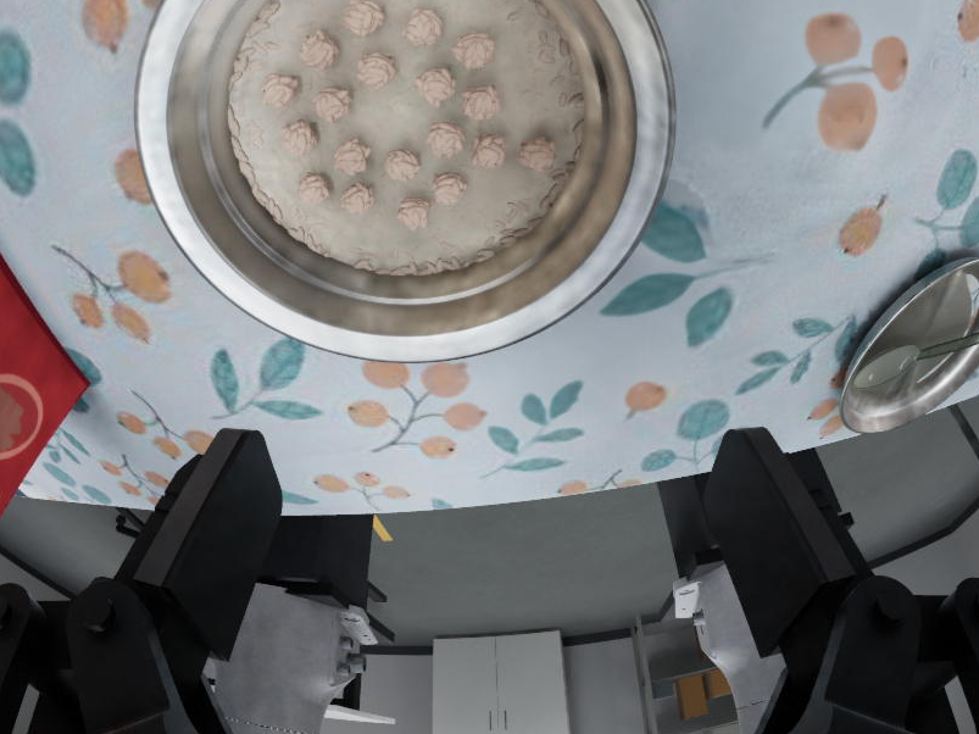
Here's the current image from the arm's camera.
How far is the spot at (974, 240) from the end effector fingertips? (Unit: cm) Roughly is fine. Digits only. 27
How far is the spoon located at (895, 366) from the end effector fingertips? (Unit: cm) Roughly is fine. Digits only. 26
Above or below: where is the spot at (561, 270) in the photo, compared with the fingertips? above
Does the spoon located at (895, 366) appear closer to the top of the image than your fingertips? yes
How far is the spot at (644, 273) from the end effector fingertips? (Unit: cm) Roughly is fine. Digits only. 12
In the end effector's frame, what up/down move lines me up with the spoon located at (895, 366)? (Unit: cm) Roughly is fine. 6 down
